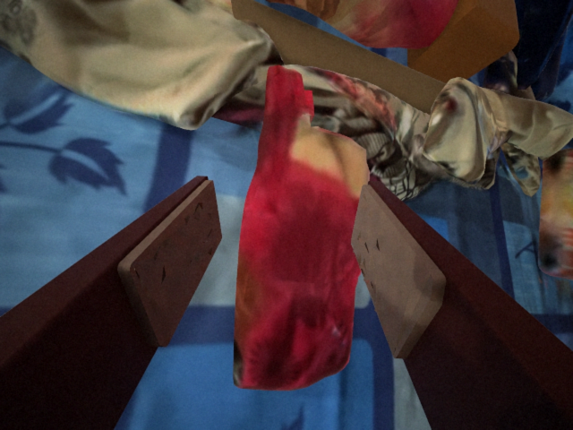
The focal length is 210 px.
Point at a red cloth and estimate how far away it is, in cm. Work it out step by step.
Position in the image: (303, 164)
Edge pixels: (287, 390), (314, 107)
Apparent span = sqrt((314 - 287)**2 + (390 - 107)**2) = 284 px
Physical span ~ 17.7 cm
Depth = focal length * physical span / apparent span = 210 * 17.7 / 284 = 13.1 cm
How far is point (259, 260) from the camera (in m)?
0.14
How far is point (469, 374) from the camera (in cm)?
2.7
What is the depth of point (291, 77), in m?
0.15
